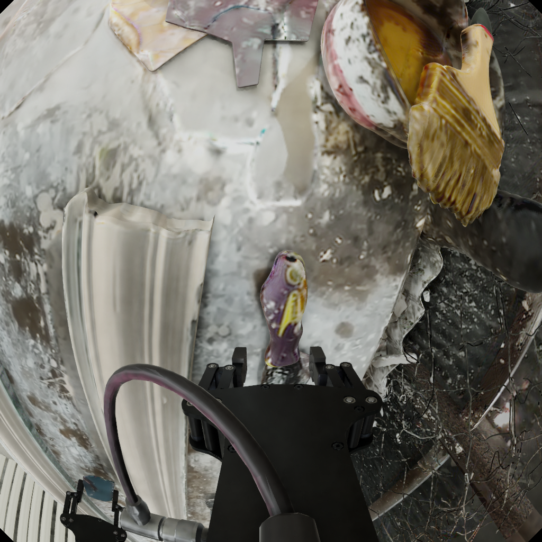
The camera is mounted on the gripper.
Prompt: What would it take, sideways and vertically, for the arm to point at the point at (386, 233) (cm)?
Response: 10 cm to the right / 9 cm up

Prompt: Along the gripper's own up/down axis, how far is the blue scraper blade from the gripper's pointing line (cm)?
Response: 25 cm down

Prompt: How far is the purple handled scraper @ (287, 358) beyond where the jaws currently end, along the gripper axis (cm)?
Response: 3 cm

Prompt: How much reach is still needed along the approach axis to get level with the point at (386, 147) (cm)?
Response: 3 cm

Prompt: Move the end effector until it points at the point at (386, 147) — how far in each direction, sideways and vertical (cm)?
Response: 9 cm to the right / 16 cm up

